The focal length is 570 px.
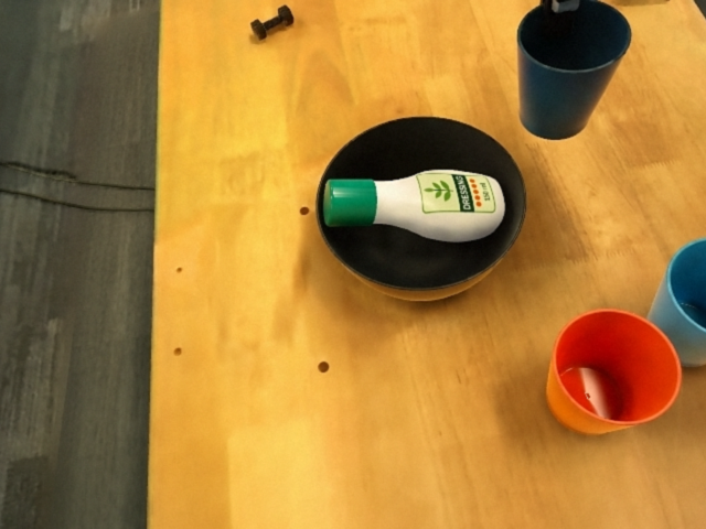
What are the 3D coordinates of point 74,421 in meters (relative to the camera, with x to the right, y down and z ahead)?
(-0.625, 0.353, 1.272)

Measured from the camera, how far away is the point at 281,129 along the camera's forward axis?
2.000 ft

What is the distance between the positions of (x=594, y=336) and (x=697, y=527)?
14.3 cm

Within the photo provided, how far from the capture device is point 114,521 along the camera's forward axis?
116.1 centimetres

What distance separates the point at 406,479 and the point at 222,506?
0.470 feet

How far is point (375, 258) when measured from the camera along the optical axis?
1.690 feet

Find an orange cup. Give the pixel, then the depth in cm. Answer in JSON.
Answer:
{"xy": [618, 358], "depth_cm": 42.3}

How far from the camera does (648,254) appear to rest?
49.0 cm

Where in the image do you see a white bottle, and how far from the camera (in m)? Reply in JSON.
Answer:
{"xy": [464, 214], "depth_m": 0.461}

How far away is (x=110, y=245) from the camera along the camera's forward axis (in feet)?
4.877

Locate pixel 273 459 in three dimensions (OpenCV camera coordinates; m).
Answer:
(-0.063, 0.154, 0.450)

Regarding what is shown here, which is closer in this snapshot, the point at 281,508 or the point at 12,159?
the point at 281,508

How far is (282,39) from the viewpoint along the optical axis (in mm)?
675

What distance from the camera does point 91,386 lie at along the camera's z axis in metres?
1.307

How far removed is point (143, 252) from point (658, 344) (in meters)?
1.313

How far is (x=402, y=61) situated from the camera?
633 mm

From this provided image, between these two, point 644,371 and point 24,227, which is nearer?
point 644,371

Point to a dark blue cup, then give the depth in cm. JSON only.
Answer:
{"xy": [558, 108], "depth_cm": 43.2}

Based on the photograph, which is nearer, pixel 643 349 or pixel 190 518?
pixel 643 349

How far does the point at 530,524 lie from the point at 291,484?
0.177 metres
